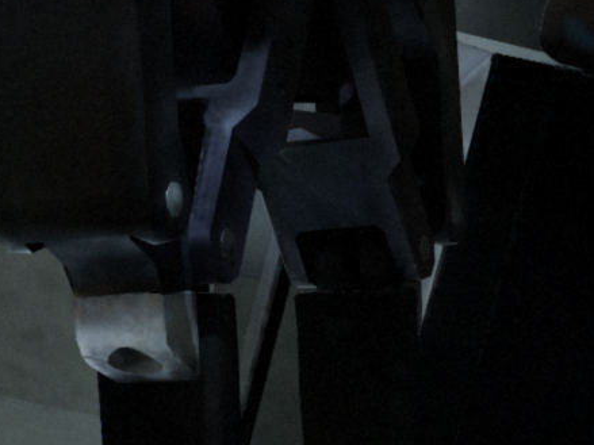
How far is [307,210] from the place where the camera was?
0.441m

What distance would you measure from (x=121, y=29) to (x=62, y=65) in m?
0.011

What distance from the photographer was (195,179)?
377 mm

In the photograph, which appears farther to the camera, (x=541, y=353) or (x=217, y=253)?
(x=541, y=353)

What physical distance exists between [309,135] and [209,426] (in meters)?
0.068

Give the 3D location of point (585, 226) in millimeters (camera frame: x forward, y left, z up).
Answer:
(971, -117, -2)

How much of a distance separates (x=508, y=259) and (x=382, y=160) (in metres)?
0.541

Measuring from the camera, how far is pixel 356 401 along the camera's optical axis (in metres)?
0.443

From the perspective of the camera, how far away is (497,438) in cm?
97.8

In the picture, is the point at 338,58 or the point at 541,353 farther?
the point at 541,353

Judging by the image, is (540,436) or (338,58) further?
(540,436)

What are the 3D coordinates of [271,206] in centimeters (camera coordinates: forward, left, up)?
(44.3, 0.5, 0.3)

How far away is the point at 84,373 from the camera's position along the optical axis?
4.755 ft

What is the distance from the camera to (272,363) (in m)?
1.207

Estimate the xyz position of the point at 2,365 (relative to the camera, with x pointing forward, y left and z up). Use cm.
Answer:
(144.0, 17.8, -8.7)

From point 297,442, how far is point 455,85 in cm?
65.5

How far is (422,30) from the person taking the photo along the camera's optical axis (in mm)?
457

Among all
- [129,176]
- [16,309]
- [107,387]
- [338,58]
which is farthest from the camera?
[16,309]

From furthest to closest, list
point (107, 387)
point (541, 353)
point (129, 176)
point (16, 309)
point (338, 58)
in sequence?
point (16, 309), point (541, 353), point (338, 58), point (107, 387), point (129, 176)

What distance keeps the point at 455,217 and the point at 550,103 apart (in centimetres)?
50.6

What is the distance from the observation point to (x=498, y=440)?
97.8 centimetres

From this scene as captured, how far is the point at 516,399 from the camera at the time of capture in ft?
3.204

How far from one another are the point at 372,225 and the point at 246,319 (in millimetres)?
856
